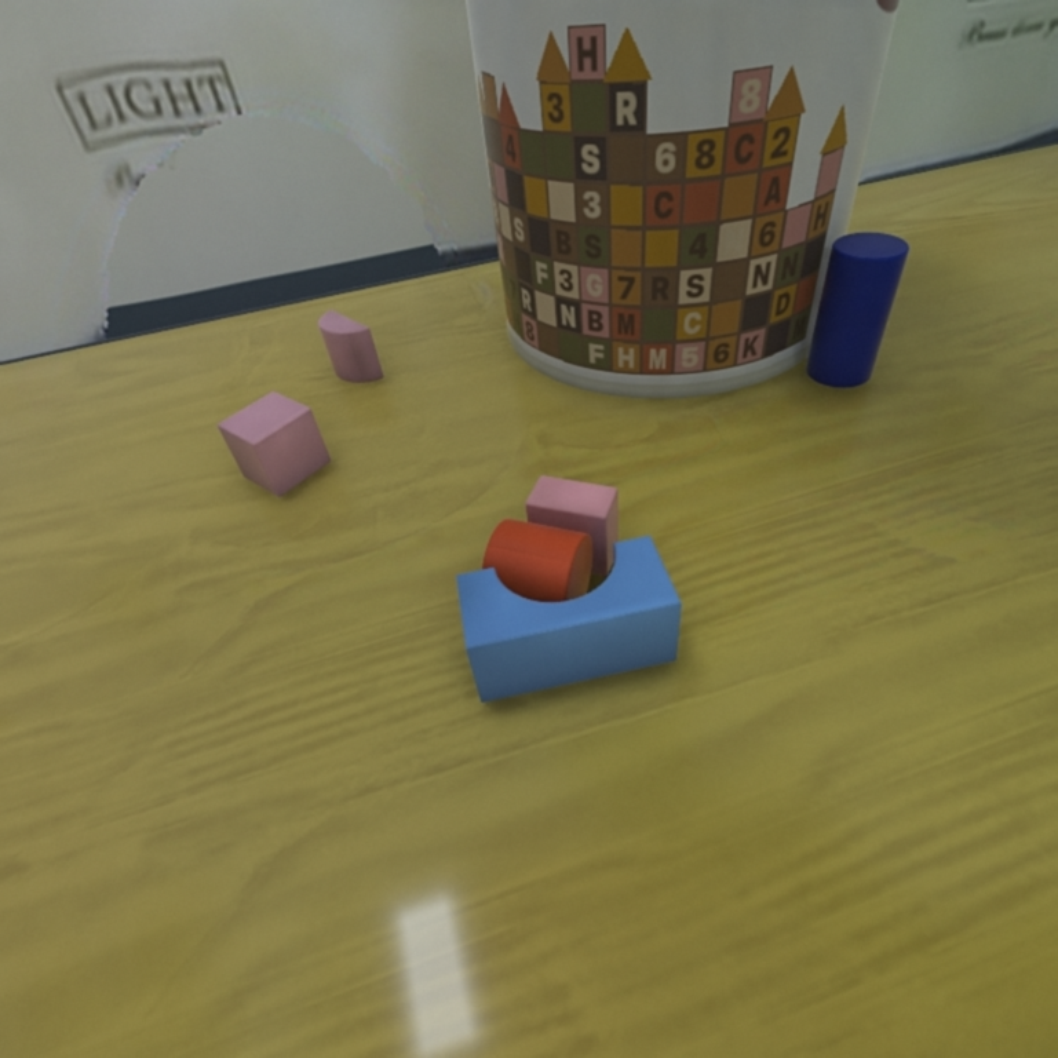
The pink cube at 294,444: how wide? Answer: approx. 40 millimeters
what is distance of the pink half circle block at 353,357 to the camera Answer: approx. 328 millimeters
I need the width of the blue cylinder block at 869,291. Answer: approx. 28 millimeters
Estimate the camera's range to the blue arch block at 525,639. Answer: approx. 178 millimeters
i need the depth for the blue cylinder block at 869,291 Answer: approx. 260 millimeters
